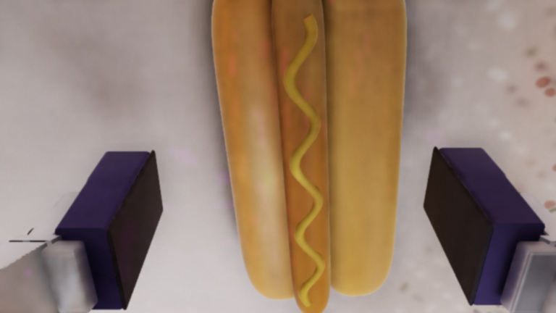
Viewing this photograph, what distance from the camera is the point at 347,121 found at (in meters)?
0.106

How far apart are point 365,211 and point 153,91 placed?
0.218ft

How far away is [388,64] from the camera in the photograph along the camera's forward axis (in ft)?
0.329

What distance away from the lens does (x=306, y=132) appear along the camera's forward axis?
10.2 cm

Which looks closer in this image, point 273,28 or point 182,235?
point 273,28

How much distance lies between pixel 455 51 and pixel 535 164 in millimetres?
39

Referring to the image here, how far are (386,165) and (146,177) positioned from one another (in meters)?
0.057

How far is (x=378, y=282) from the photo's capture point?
5.20 inches

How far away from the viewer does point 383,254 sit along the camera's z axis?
0.126m

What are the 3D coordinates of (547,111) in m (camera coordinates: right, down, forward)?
(0.070, -0.012, 0.120)

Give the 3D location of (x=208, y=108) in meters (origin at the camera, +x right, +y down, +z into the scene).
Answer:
(-0.020, -0.014, 0.130)

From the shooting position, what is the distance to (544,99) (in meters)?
0.118

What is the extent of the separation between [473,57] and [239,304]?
0.112 m

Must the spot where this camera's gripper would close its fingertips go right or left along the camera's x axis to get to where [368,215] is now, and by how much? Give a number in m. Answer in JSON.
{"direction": "right", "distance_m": 0.019}

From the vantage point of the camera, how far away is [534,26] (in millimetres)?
110

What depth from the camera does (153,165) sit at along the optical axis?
0.112 metres

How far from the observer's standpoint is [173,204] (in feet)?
0.477

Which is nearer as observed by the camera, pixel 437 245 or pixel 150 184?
pixel 150 184

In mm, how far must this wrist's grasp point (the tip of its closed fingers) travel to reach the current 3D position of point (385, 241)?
31

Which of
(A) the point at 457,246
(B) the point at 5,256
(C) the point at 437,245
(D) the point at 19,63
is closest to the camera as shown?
(B) the point at 5,256

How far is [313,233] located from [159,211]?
4.0 centimetres

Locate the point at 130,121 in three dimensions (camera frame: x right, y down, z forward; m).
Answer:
(-0.042, -0.010, 0.132)

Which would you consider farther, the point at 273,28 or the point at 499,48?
the point at 499,48

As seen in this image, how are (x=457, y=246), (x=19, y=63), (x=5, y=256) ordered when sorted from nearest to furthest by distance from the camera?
(x=5, y=256) → (x=457, y=246) → (x=19, y=63)

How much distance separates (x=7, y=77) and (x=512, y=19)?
0.132 meters

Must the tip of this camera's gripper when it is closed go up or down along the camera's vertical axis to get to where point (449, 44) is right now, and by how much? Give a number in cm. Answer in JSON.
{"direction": "up", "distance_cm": 3.5}

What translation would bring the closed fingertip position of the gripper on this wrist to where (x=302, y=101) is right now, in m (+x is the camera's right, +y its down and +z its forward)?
(0.001, -0.018, -0.021)
